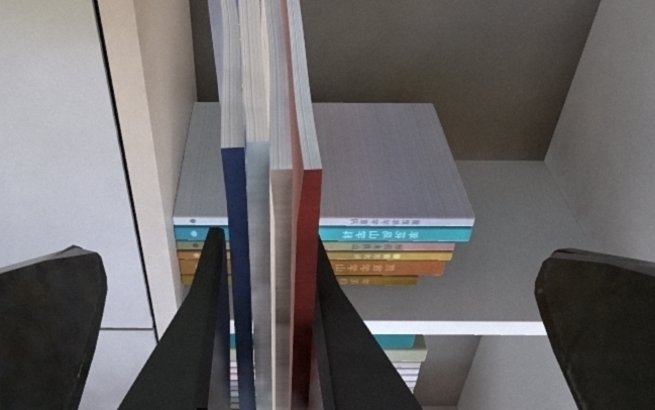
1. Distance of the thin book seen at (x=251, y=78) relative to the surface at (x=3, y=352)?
Approx. 9.1 centimetres.
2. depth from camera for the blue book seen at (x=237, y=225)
Approx. 14.9 centimetres.
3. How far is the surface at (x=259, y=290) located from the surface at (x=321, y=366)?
Approx. 2.5 centimetres.
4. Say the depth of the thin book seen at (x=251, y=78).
Approx. 14.9 centimetres.
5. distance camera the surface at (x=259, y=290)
Approx. 16.3 centimetres.
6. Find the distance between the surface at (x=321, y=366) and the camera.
Approx. 15.6 centimetres.
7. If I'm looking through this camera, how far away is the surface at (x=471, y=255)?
Approx. 57.4 centimetres.
